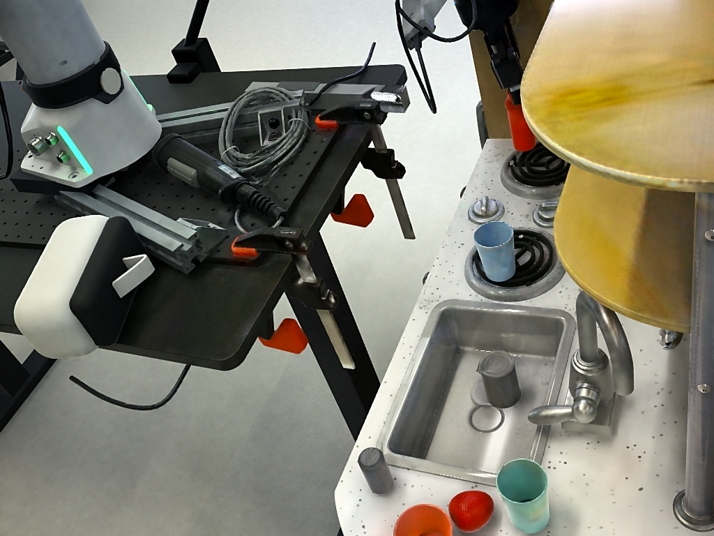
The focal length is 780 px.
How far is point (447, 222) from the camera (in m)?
2.021
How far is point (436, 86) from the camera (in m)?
2.518
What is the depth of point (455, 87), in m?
2.485
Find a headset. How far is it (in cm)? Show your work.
Location: (77, 303)
Endpoints: (47, 357), (122, 216)
Apparent span = sqrt((122 - 47)^2 + (357 - 216)^2) = 160 px
Physical span ≈ 18.9 cm
Depth = focal length * physical span / apparent span = 780 * 18.9 / 160 = 92.1 cm
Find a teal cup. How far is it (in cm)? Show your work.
Location: (527, 516)
Endpoints: (512, 459), (542, 529)
Apparent span = sqrt((542 - 512)^2 + (529 - 459)^2) = 76 px
Physical span ≈ 7.6 cm
Depth = focal length * physical span / apparent span = 780 * 7.6 / 76 = 78.0 cm
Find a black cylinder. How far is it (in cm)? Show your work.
Location: (206, 167)
Endpoints: (214, 193), (230, 168)
Apparent span = sqrt((230 - 214)^2 + (193 - 168)^2) = 30 px
Physical span ≈ 4.0 cm
Depth = focal length * physical span / apparent span = 780 * 4.0 / 30 = 104.0 cm
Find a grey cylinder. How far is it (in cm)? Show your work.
Location: (507, 394)
Endpoints: (489, 351), (510, 406)
Apparent span = sqrt((510 - 489)^2 + (406 - 351)^2) = 59 px
Physical span ≈ 7.4 cm
Depth = focal length * physical span / apparent span = 780 * 7.4 / 59 = 97.8 cm
